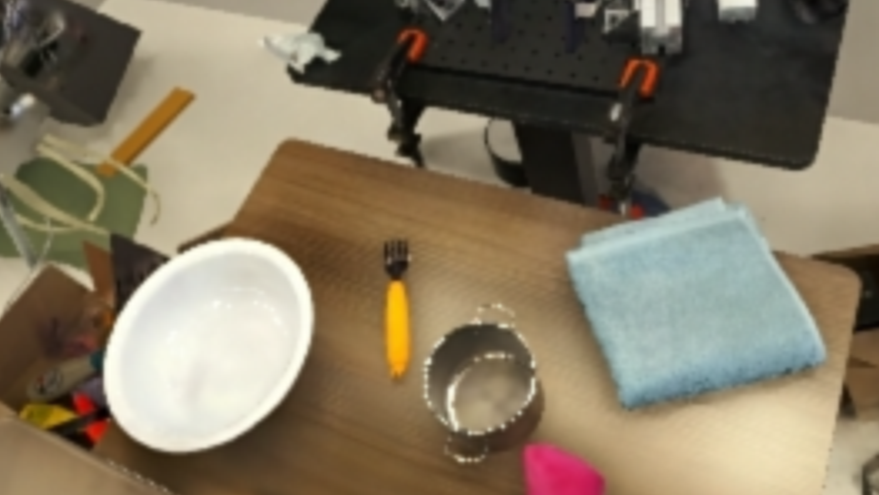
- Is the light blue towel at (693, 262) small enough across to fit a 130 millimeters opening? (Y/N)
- N
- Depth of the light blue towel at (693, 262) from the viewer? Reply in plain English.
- As far as I can tell, the light blue towel at (693, 262) is 702 millimeters from the camera.
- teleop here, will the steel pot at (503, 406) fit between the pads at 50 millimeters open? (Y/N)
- N
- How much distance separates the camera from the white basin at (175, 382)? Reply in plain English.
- Measured from the camera, the white basin at (175, 382) is 784 millimeters away.
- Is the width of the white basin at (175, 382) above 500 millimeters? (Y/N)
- N
